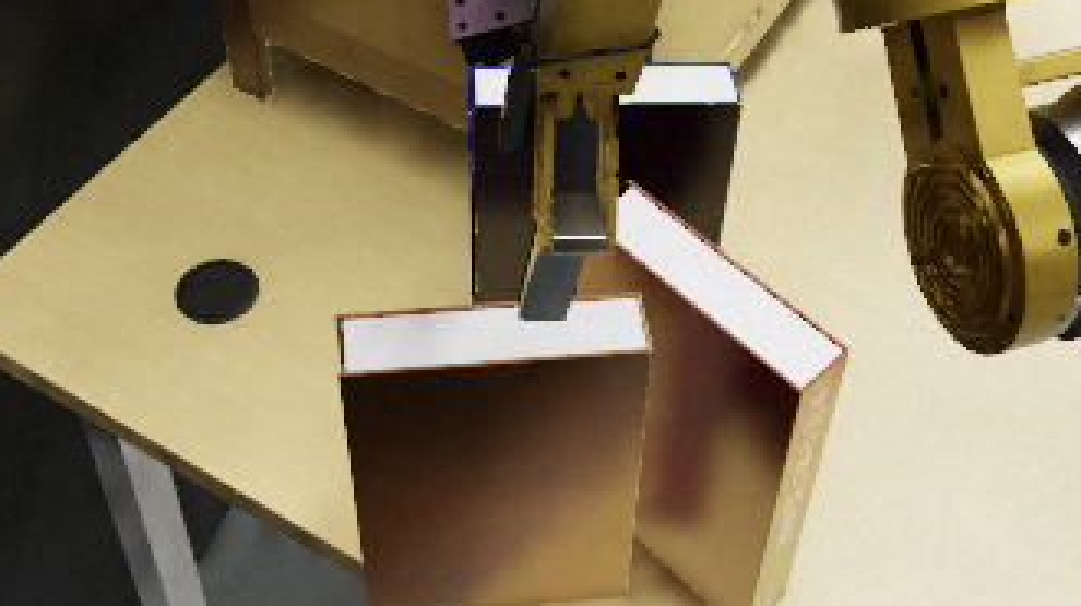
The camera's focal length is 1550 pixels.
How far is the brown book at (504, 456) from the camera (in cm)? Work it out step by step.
Actual size: about 15.7 cm
Opposite edges: (350, 468), (641, 446)
Size in the image = sqrt((641 - 350)^2 + (468 - 446)^2) = 292 px
Distance = focal length * actual size / size in the image = 1550 * 15.7 / 292 = 83.3 cm
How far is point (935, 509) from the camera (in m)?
1.018
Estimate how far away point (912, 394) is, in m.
1.082
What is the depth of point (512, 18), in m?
0.630
